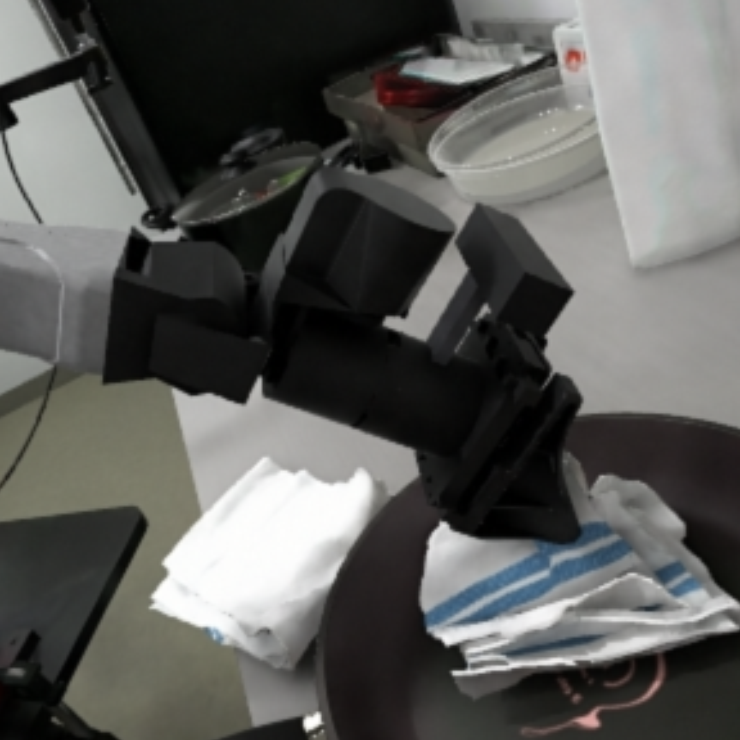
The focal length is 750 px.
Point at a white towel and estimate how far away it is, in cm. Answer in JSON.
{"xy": [281, 522], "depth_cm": 62.1}
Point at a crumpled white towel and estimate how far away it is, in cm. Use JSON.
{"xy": [620, 607], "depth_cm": 42.6}
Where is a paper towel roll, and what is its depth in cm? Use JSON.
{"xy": [695, 52], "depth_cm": 63.8}
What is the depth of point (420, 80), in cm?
125.6
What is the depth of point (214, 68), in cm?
147.6
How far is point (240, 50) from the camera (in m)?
1.474
